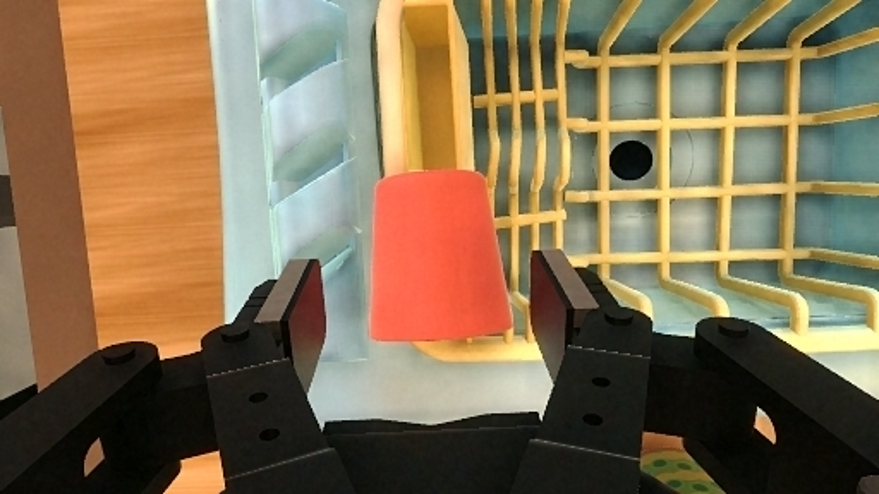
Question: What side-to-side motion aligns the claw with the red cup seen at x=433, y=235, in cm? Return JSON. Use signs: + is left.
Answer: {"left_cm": -0.2}

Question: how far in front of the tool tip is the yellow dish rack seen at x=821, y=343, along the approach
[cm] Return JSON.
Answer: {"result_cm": 3.5}

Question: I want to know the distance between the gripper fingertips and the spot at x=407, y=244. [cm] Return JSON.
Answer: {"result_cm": 2.2}

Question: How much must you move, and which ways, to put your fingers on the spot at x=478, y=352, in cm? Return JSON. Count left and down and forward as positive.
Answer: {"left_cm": -1.7, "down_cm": 4.0, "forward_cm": 4.2}

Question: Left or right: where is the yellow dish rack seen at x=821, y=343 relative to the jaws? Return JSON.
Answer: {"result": "right"}

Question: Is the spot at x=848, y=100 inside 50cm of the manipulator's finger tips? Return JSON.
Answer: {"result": true}

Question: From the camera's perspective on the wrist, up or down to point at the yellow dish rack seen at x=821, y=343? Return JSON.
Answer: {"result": "down"}

